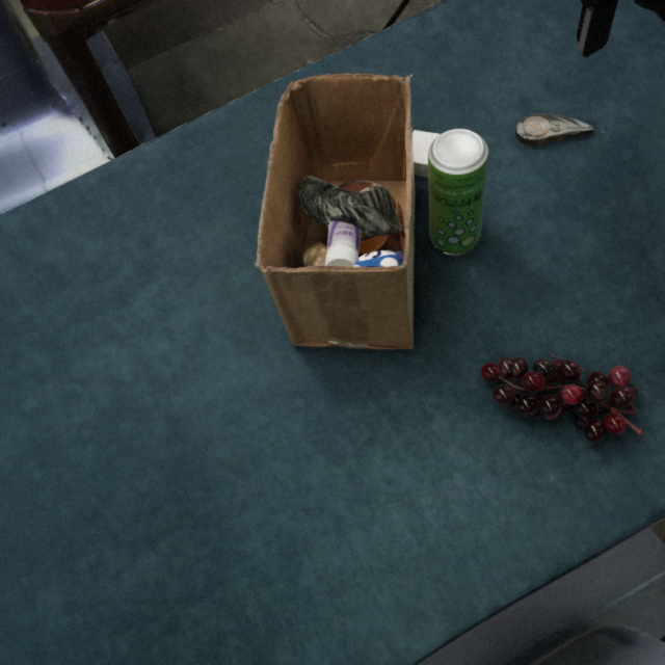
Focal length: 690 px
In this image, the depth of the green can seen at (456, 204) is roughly 27 in.
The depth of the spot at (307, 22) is 85 in.
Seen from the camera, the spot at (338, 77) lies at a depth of 28 in.
